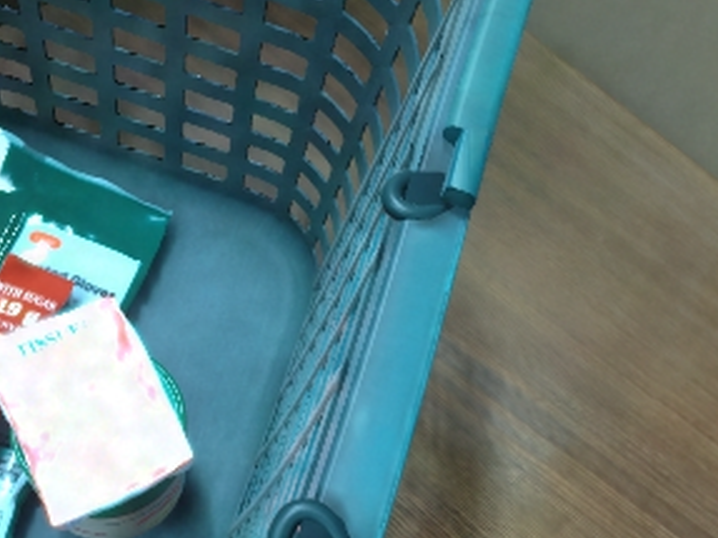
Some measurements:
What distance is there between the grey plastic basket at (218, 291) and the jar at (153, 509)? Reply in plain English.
The grey plastic basket at (218, 291) and the jar at (153, 509) are 13.9 centimeters apart.

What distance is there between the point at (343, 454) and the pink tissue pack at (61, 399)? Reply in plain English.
The point at (343, 454) and the pink tissue pack at (61, 399) are 16.8 centimeters apart.

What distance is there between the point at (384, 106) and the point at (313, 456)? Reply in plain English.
The point at (384, 106) and the point at (313, 456) are 41.6 centimeters apart.

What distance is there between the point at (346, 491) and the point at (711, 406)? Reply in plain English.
The point at (346, 491) and the point at (711, 406) are 41.1 centimeters apart.

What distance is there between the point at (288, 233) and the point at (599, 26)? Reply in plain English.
The point at (288, 233) and the point at (599, 26) are 28.2 centimeters apart.

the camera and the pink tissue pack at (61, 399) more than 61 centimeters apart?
no

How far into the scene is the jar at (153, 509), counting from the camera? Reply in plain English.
The jar at (153, 509) lies at roughly 36.5 centimeters from the camera.

